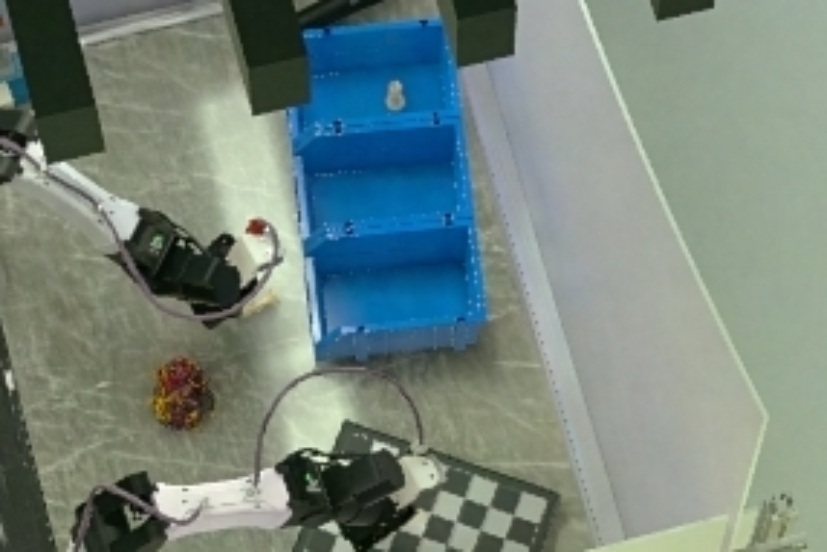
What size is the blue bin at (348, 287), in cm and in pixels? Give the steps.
True size ~ 24.5 cm
Edge pixels: (307, 300), (482, 280)
Size in pixels = sqrt((482 - 307)**2 + (300 - 280)**2) = 176 px
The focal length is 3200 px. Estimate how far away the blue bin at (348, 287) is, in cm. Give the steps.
Distance = focal length * true size / size in pixels = 3200 * 24.5 / 176 = 445.5 cm
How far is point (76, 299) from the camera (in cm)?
442.5
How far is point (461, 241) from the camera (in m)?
4.395
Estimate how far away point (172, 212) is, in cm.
446.8
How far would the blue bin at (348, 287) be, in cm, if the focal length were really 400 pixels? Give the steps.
Distance = focal length * true size / size in pixels = 400 * 24.5 / 176 = 55.7 cm
